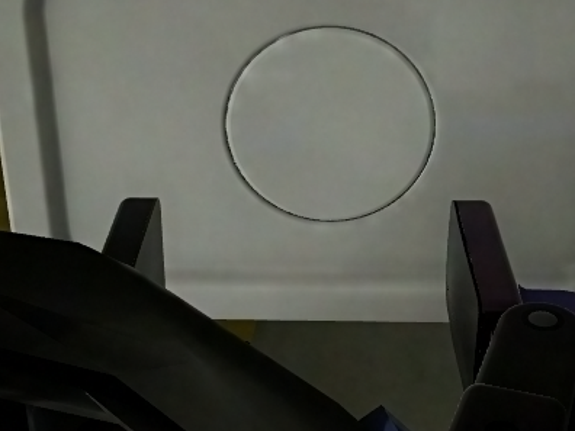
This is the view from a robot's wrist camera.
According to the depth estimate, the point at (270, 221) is 0.25 m from the camera.
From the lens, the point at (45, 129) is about 0.24 m away.
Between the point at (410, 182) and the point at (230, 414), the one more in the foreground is the point at (230, 414).
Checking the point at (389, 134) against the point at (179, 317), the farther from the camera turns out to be the point at (389, 134).
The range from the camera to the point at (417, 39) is 0.23 m.
